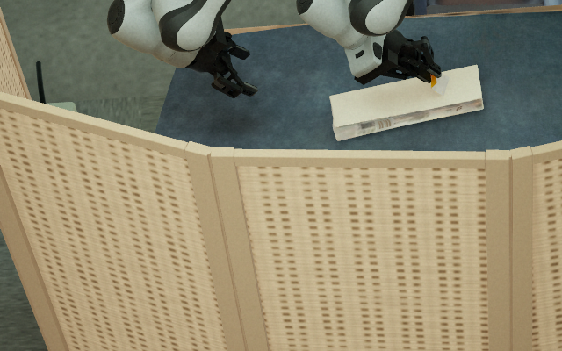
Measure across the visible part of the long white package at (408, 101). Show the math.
True size ≈ 29.5 cm
Edges: (332, 118), (480, 86)
Size in the image = √((480 − 332)² + (118 − 86)²) = 151 px
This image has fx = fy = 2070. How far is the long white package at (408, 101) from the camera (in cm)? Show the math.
Distance from the camera = focal length × true size / size in the image = 2070 × 29.5 / 151 = 404.4 cm
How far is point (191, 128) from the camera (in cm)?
411.8
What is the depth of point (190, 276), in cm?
323.5
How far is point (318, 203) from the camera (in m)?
2.994
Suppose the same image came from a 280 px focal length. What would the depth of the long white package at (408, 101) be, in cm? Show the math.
Distance from the camera = focal length × true size / size in the image = 280 × 29.5 / 151 = 54.7 cm
